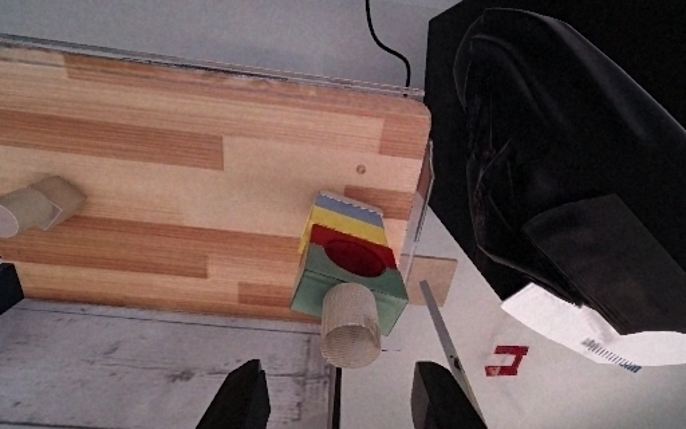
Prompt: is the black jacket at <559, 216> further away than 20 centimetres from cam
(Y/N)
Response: Y

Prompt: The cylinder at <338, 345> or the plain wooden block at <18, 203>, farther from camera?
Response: The plain wooden block

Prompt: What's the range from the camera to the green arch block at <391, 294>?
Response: 16.6 centimetres

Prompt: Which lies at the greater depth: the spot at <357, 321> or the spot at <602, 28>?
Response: The spot at <602, 28>

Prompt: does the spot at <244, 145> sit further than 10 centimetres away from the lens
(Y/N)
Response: Y

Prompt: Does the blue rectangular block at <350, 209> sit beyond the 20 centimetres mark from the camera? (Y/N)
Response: Y

